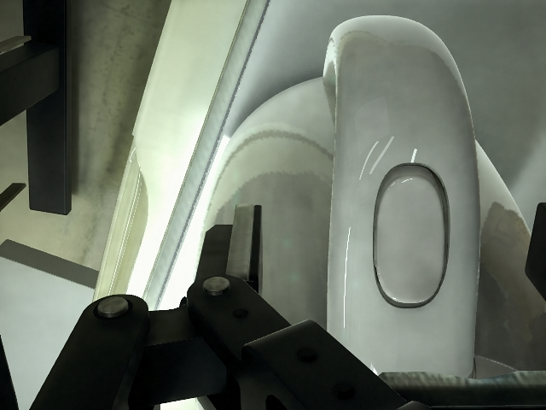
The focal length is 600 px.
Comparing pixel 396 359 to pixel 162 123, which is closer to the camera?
pixel 396 359

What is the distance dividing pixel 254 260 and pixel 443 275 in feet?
0.155

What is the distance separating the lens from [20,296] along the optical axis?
0.555m

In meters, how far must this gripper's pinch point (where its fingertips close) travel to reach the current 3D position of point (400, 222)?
0.028

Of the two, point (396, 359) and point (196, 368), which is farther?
point (396, 359)

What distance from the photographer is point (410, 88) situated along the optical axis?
5.68 inches

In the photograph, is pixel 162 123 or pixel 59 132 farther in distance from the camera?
pixel 59 132

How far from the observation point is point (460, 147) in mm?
141

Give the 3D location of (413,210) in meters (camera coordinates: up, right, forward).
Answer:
(-0.001, 0.032, 0.138)

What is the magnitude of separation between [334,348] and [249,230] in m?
0.055

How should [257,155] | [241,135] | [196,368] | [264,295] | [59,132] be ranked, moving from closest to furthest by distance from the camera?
[196,368] < [264,295] < [257,155] < [241,135] < [59,132]

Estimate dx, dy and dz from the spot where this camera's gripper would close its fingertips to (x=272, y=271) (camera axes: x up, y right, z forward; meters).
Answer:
(-0.016, -0.033, 0.021)

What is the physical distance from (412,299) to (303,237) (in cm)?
5.8

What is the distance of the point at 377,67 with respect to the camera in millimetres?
150

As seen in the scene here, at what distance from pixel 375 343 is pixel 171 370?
5.7 cm

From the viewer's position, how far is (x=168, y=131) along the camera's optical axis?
0.346 metres

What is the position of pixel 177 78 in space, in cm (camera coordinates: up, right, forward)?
(7.0, -5.3, 33.3)

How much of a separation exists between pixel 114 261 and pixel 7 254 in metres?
0.181

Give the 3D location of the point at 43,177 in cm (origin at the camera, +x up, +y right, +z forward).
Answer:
(5.5, -45.7, 119.4)

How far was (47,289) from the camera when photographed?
0.550 meters

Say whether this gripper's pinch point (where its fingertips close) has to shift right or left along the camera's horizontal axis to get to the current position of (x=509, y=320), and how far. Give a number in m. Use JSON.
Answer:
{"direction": "right", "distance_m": 0.034}

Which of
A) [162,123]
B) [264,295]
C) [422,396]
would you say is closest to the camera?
[422,396]

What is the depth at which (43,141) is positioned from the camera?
1162 mm

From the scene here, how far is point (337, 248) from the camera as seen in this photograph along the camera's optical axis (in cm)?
14.5

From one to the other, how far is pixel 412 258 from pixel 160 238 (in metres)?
0.258

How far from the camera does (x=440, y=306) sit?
0.144 m

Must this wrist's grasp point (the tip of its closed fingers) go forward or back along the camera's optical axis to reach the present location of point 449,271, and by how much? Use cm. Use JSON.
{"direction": "back", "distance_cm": 2.4}
